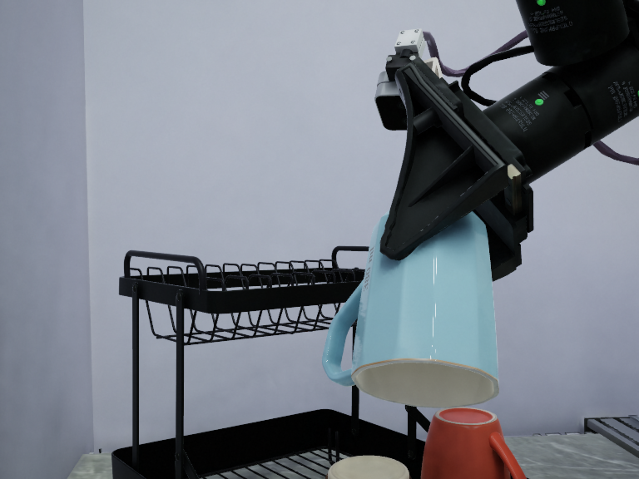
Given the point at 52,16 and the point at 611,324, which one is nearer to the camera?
the point at 52,16

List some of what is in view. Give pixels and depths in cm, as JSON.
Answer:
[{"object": "black dish rack", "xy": [345, 432], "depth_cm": 85.9}, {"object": "light blue cup", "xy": [453, 356], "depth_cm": 36.8}]

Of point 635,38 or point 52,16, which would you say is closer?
point 635,38

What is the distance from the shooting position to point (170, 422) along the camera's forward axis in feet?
3.333

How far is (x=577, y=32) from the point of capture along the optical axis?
16.56 inches

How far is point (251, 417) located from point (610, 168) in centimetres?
64.7

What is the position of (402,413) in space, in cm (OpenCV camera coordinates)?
(12.3, 25.9, 105.8)

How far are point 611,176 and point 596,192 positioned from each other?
34 mm

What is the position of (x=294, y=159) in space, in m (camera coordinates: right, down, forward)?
(-0.036, -0.114, 1.012)

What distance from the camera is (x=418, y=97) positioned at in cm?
43.6

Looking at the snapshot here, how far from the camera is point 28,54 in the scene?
0.736m

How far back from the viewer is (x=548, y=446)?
0.946 metres

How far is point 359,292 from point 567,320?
0.707 m

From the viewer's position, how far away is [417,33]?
0.506 meters

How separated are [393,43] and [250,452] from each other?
1.943 feet

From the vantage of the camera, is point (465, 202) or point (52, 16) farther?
point (52, 16)

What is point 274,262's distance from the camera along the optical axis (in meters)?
1.019

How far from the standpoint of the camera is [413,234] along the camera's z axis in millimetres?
402
